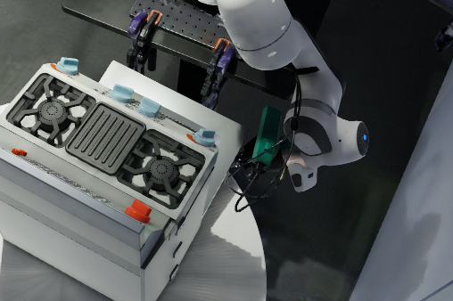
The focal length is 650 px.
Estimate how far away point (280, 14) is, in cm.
106.9
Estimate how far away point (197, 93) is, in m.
1.917
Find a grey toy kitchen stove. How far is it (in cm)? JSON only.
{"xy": [78, 202], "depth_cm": 95.4}
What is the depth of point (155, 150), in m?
1.159
